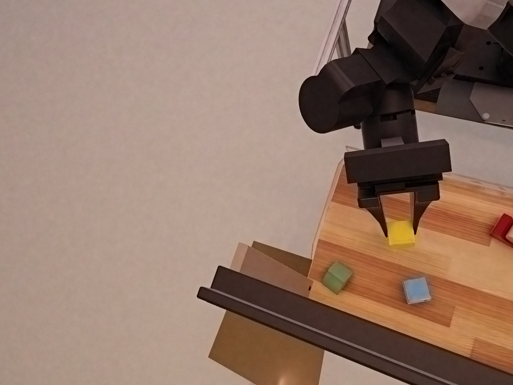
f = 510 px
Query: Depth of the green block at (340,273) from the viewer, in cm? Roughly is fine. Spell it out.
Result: seventy-two centimetres
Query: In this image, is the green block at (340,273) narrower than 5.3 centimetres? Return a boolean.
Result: true
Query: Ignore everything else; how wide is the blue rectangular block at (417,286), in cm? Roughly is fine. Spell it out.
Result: three centimetres
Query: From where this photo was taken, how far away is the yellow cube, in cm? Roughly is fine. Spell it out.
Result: sixty centimetres
